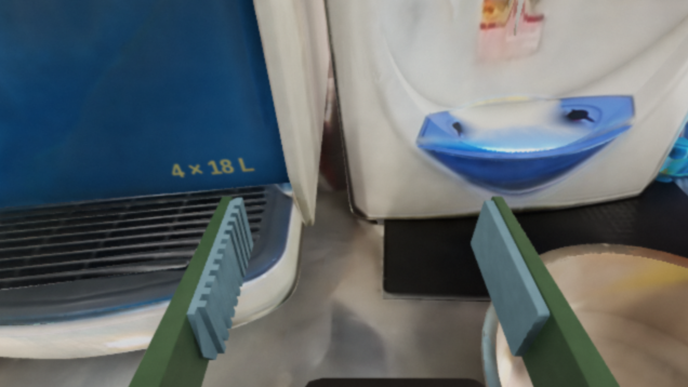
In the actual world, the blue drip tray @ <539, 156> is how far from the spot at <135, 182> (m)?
0.322 m.
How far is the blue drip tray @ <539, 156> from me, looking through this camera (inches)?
11.0 in.
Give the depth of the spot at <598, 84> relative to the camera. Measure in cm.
30.9 cm.
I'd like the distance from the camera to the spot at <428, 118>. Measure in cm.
29.3 cm.
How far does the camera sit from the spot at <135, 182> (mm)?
290 mm.
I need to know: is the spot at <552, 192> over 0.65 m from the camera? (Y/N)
N.
